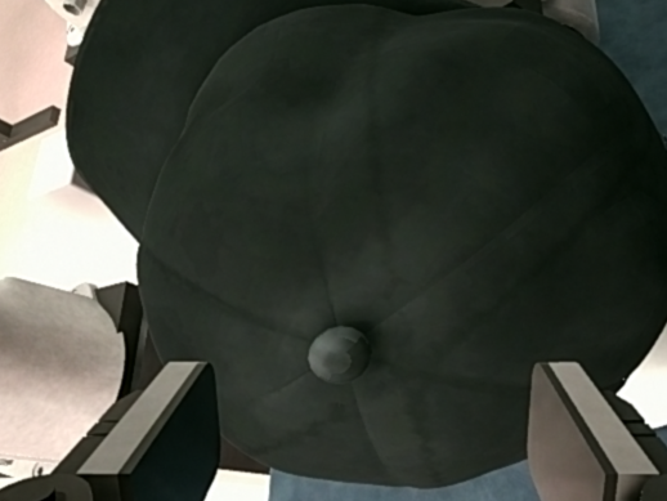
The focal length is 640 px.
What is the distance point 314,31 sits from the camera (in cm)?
19.4

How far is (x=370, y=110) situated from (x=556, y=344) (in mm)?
79

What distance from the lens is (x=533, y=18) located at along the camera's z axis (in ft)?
0.706

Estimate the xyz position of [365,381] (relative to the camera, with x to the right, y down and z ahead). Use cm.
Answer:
(0.8, 3.5, 16.8)

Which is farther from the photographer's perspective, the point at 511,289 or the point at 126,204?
the point at 126,204

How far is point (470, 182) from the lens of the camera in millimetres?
155

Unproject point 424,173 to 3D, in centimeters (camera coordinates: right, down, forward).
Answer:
(2.2, -1.9, 15.5)

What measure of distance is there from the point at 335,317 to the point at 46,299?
18.55 inches

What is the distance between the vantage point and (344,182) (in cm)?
15.9

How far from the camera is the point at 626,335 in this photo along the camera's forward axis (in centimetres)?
17.8

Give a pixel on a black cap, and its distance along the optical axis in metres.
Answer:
[287,111], 0.176 metres

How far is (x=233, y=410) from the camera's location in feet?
0.601

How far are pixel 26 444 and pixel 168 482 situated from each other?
0.507 m

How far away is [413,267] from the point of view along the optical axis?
0.156 metres

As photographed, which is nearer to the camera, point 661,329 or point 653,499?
point 653,499

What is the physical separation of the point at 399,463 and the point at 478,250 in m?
0.070

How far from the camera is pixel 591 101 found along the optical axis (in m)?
0.169

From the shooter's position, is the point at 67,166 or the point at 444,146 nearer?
the point at 444,146
